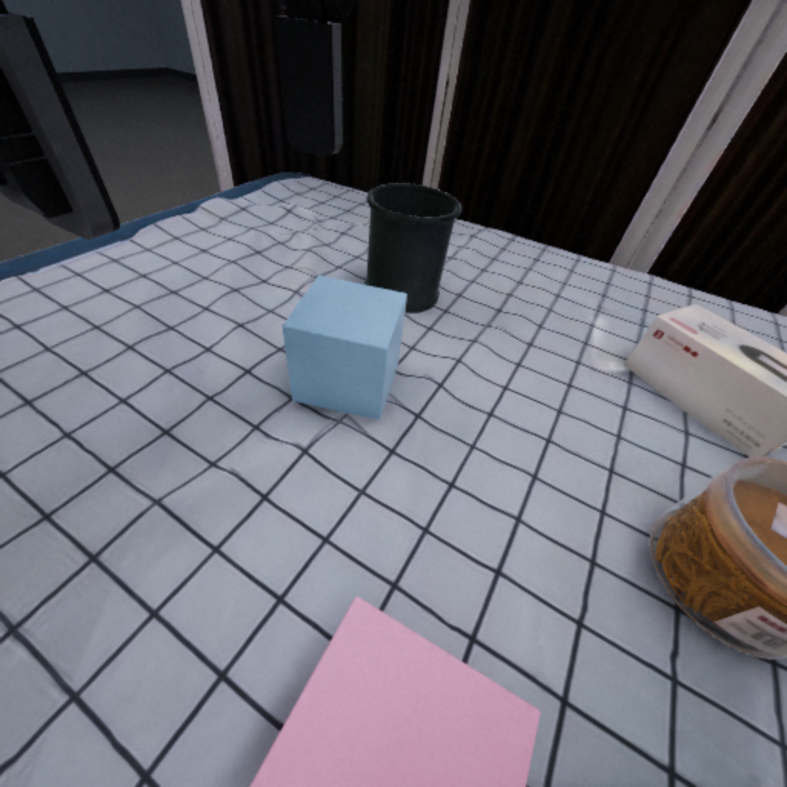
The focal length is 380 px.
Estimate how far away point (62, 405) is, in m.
0.271
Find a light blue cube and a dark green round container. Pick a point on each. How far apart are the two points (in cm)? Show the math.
Light blue cube: at (320, 337), depth ≈ 24.3 cm
Dark green round container: at (409, 209), depth ≈ 39.6 cm
Difference in the image plane ≈ 16.8 cm
Depth difference = 39.6 - 24.3 = 15.3 cm
Total distance = sqrt(difference in the image plane^2 + depth difference^2) = sqrt(16.8^2 + 15.3^2) = 22.7 cm
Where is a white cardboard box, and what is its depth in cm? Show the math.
Pixel: (740, 380)
Opposite edges: (694, 418), (751, 335)
Apparent size = sqrt((751 - 694)^2 + (418 - 335)^2) = 101 px
Real size ≈ 8.3 cm
Depth = focal length * real size / apparent size = 380 * 8.3 / 101 = 31.2 cm
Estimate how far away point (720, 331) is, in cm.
32.1
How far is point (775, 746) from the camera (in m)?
0.177
